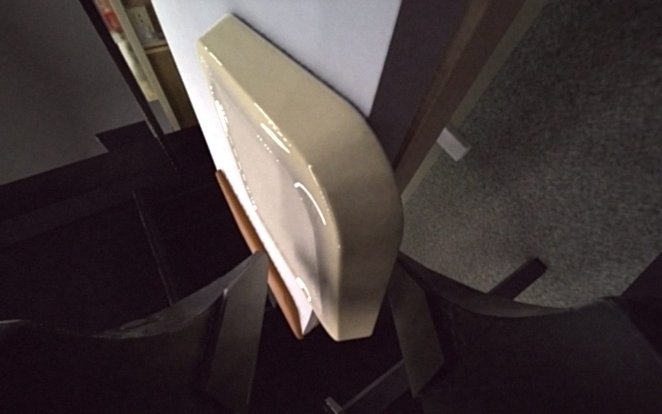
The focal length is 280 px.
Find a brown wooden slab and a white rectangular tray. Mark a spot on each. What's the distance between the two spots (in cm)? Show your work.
Brown wooden slab: at (277, 283), depth: about 47.6 cm
White rectangular tray: at (262, 105), depth: about 9.0 cm
Offset in the image plane: about 17.6 cm
Depth offset = 47.6 - 9.0 = 38.6 cm
Straight-line distance = sqrt(offset in the image plane^2 + depth offset^2) = sqrt(17.6^2 + 38.6^2) = 42.4 cm
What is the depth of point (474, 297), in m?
0.076
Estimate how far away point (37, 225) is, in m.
1.415
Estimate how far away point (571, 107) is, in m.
0.577
